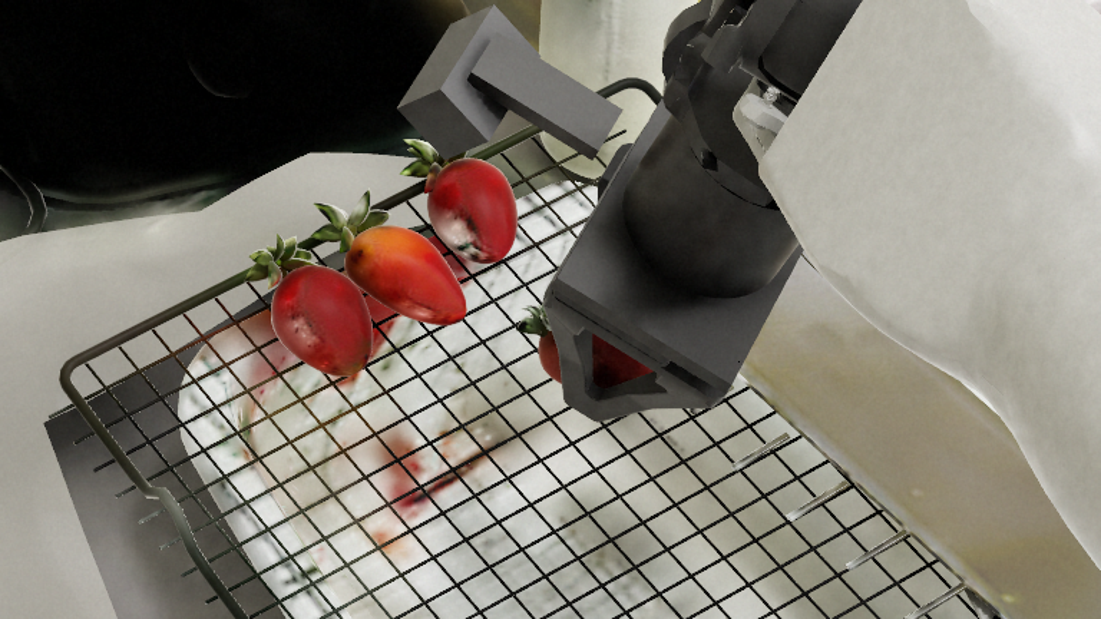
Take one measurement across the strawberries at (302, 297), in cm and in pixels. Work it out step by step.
Real span ≈ 5.8 cm
Edges: (255, 250), (366, 362)
Span in the image = √((366 - 255)² + (362 - 250)²) = 158 px
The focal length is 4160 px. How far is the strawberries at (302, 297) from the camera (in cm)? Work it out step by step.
Distance from the camera = focal length · real span / span in the image = 4160 · 5.8 / 158 = 152.7 cm
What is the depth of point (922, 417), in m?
1.455
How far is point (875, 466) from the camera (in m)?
1.440
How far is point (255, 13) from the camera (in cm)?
158.6
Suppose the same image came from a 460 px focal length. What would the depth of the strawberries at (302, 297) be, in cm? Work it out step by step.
Distance from the camera = focal length · real span / span in the image = 460 · 5.8 / 158 = 16.9 cm
